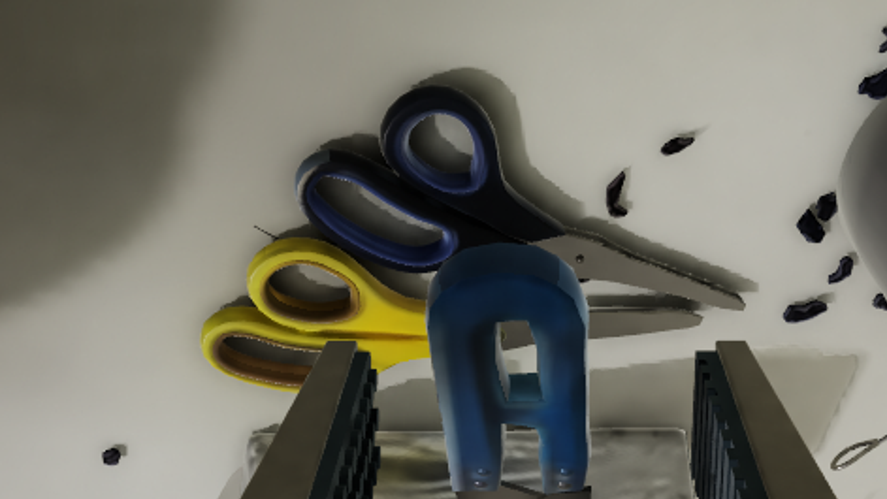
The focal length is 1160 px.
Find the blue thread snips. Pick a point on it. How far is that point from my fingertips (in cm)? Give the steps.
Where the fingertips would meet: at (535, 404), depth ≈ 16.4 cm
Blue thread snips: at (548, 402), depth ≈ 17.5 cm
Forward = object depth - fingertip depth = 17.5 - 16.4 = 1.1 cm
Right of the fingertips ≈ 0.2 cm
Down from the fingertips ≈ 0.2 cm
Straight-line distance = √(forward² + right² + down²) = √(1.1² + 0.2² + 0.2²) = 1.1 cm
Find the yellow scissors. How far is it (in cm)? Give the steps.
Location: (275, 322)
Edges: (199, 337), (393, 290)
Apparent span = √((393 - 199)² + (337 - 290)²) = 200 px
Real span ≈ 7.6 cm
Depth = focal length × real span / apparent span = 1160 × 7.6 / 200 = 44.1 cm
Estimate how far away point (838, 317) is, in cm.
53.5
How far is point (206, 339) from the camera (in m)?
0.45
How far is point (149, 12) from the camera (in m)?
0.38
